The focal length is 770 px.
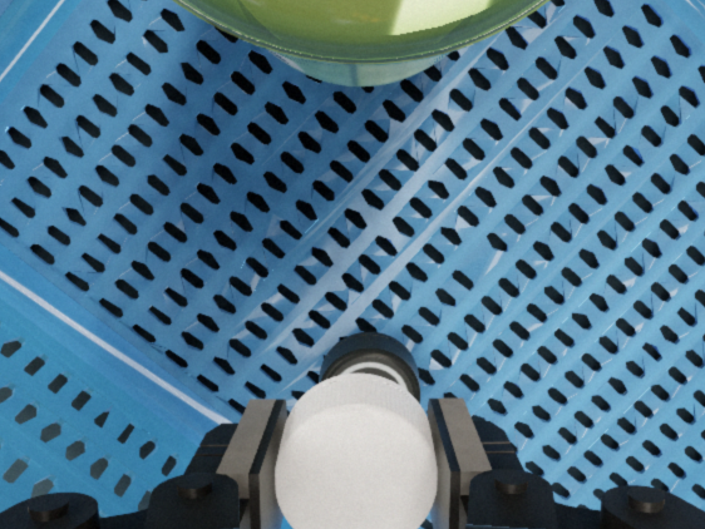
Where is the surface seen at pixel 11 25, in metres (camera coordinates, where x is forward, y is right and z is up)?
(0.215, -0.088, 0.062)

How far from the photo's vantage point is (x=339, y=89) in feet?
0.720

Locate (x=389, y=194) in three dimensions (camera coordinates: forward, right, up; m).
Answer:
(0.225, 0.011, 0.020)

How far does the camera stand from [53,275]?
0.231 m

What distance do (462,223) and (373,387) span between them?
9.4cm

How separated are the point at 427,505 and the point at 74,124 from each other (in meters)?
0.148

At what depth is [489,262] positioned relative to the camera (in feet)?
0.748

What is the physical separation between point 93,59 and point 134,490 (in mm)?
119

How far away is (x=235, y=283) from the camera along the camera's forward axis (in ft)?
0.775

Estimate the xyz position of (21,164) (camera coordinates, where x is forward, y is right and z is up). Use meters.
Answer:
(0.225, -0.091, 0.027)

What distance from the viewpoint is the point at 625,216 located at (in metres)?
0.231

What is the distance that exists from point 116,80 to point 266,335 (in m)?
0.084

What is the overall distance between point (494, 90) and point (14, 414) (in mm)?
153

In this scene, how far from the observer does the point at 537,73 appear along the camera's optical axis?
218 millimetres

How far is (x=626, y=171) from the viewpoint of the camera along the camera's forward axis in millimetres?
223

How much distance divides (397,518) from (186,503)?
0.148 ft

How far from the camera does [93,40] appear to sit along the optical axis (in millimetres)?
218

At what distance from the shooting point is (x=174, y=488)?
0.364 feet
